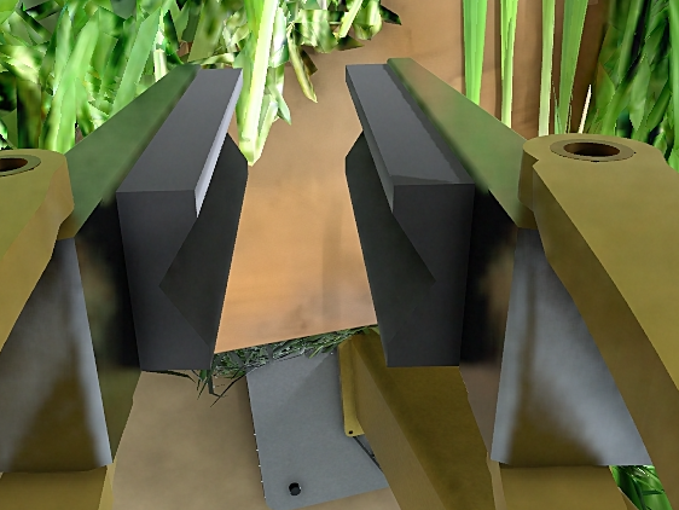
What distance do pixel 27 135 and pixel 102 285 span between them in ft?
0.570

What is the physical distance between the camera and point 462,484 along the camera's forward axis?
66.8 cm

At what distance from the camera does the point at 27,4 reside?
0.669 ft

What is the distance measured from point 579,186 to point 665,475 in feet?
0.078

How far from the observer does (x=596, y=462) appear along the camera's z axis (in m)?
0.062

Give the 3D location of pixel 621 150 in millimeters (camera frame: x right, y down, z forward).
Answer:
(21, -8, 55)

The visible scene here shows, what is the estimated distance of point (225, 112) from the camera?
0.308 ft

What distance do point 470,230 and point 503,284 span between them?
11 mm

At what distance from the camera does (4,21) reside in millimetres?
185

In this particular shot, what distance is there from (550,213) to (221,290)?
0.048m

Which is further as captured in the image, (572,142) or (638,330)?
(572,142)

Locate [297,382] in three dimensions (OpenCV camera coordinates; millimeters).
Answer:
(-58, 172, 941)

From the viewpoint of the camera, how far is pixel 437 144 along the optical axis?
7.8 centimetres

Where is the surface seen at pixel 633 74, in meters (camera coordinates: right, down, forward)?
(0.139, -0.086, 0.348)

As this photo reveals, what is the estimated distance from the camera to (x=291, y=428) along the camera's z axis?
971 millimetres

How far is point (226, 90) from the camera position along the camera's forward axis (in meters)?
0.107

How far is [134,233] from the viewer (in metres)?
0.066

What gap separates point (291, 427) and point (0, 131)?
81.0 cm

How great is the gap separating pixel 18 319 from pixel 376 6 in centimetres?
27.9
